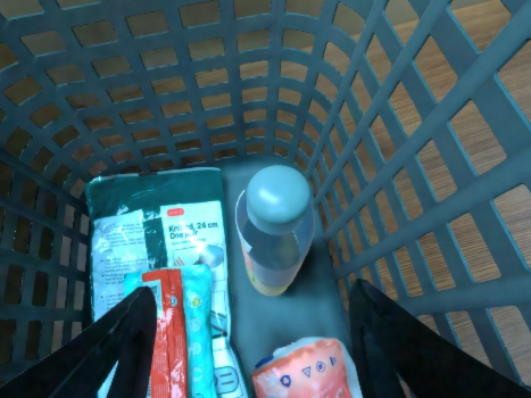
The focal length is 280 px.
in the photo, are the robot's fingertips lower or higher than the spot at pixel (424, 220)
Lower.

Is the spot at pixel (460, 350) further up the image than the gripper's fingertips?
Nope.

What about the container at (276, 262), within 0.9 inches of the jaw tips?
Nope.

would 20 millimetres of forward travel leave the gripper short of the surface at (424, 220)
Yep.

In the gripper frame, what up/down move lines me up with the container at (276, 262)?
Down: 0.9 inches.

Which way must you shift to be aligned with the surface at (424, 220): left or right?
Right.

